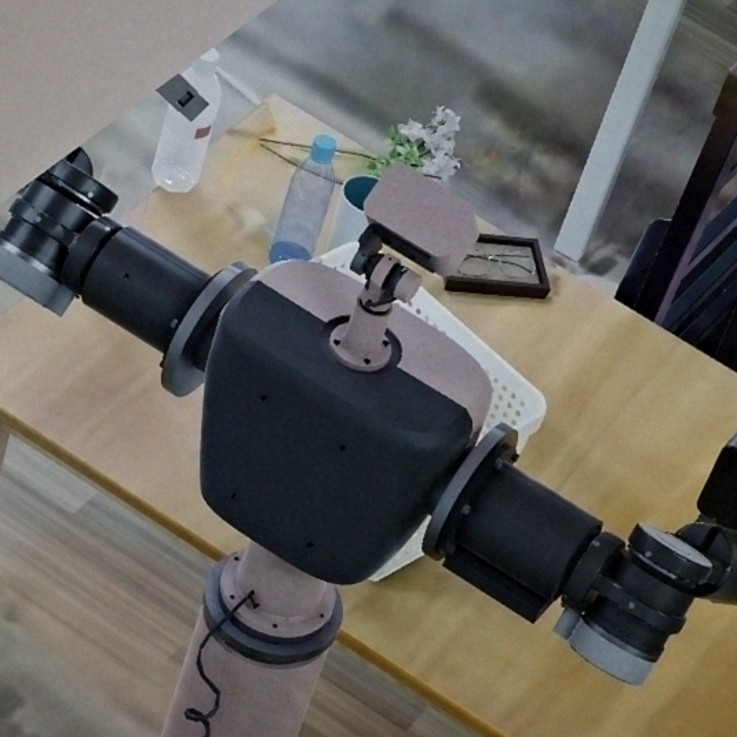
Q1. From where the camera sits, does the thin rimmed eyeglasses at pixel [477, 256] lie nearer than pixel [251, 579]?
A1. No.

Q2. Straight-line distance, the clear bottle at pixel [292, 218] to the thin rimmed eyeglasses at pixel [477, 256] in m?
A2. 0.30

Q3. Between pixel [241, 583] and the clear bottle at pixel [292, 218], which is at greater depth?
A3. clear bottle at pixel [292, 218]

Q4. Q: distance between pixel [675, 710] and pixel [241, 583] in m?
A4. 0.61

Q5. Find which of pixel [532, 70] and pixel [115, 484] lies farther from the camera.
A5. pixel [532, 70]

Q6. Please compute the straight-line distance between pixel [267, 499] and pixel [115, 484]. (Unit: m)
A6. 0.53

Q7. I'm checking: pixel [58, 288] further than 7 m from the camera?
A7. No.

